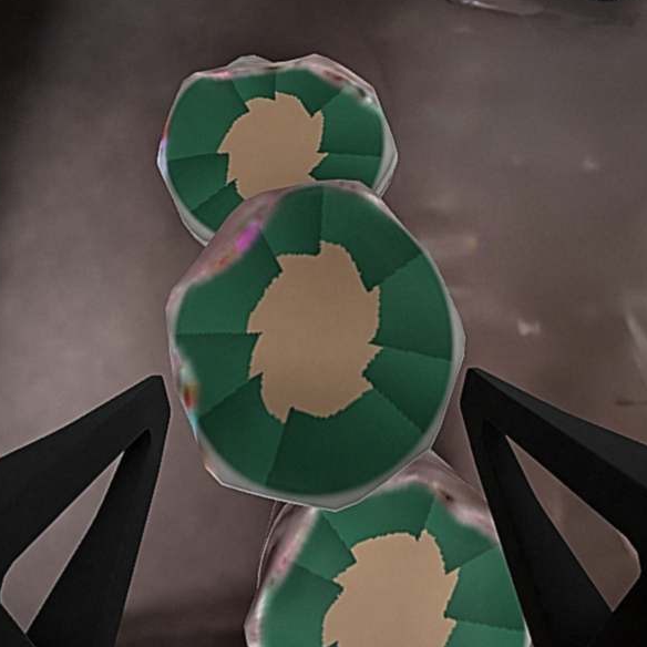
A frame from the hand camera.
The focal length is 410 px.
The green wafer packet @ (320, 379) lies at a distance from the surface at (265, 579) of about 8.1 cm.
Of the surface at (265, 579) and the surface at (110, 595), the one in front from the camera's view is the surface at (110, 595).
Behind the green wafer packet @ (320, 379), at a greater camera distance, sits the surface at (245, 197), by 4.6 cm.
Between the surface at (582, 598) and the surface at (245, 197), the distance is 15.4 cm.
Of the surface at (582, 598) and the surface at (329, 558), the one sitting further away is the surface at (329, 558).
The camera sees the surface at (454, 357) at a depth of 11.3 cm.
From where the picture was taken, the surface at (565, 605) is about 8.5 cm away.
